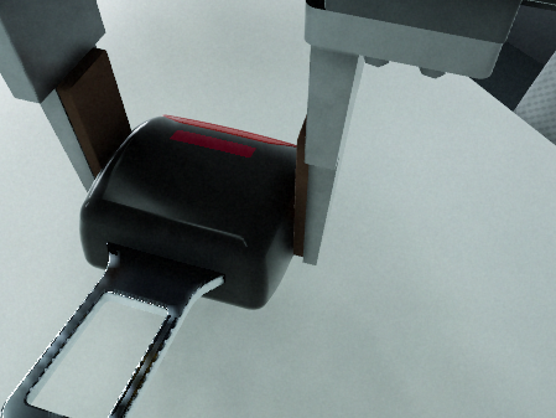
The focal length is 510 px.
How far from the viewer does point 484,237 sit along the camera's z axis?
0.658 ft

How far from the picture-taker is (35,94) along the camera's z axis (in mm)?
105

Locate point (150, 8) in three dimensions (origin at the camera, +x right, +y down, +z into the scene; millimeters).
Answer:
(-93, -149, 366)

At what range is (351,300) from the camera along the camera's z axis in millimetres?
175

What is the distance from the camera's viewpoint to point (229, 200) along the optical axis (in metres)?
0.118

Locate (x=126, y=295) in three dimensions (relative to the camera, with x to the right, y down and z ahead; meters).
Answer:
(-0.030, 0.017, 0.112)

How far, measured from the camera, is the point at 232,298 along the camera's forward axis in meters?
0.124

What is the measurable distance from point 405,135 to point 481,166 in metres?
0.041

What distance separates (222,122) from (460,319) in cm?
14.6

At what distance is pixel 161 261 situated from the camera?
0.393ft

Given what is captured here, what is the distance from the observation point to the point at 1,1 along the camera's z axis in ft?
0.293

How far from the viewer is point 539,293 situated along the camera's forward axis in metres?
0.180

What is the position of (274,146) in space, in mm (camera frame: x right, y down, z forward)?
(0, -17, 132)

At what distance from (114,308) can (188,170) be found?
68mm

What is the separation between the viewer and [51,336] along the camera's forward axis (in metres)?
0.163
